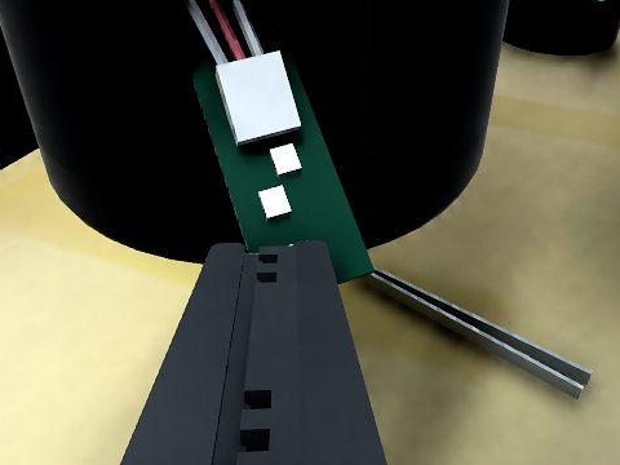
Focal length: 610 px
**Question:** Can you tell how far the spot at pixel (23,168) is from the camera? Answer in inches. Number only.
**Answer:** 12.1

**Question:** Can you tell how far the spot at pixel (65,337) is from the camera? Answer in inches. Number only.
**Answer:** 8.4

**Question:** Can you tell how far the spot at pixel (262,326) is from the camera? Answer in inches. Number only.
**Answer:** 2.0

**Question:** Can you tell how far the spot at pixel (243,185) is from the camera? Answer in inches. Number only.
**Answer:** 2.9

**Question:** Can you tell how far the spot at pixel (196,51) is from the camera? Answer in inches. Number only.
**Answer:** 3.1

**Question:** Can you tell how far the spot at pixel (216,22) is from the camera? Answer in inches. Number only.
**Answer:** 3.1

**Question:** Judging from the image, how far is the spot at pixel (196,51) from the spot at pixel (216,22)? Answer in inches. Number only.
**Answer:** 0.2

